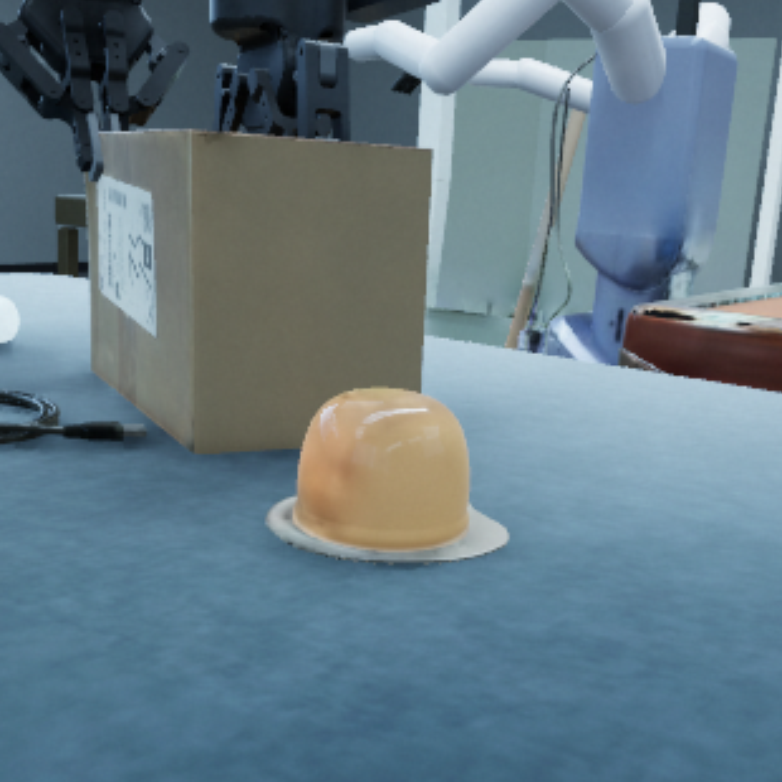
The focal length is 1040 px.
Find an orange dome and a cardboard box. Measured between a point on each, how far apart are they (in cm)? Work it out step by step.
Orange dome: at (389, 510), depth ≈ 39.6 cm
Cardboard box: at (293, 306), depth ≈ 52.7 cm
Difference in the image plane ≈ 10.2 cm
Depth difference = 52.7 - 39.6 = 13.1 cm
Total distance = √(difference in the image plane² + depth difference²) = √(10.2² + 13.1²) = 16.6 cm
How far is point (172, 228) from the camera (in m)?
0.520
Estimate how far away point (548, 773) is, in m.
0.258
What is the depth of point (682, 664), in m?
0.323
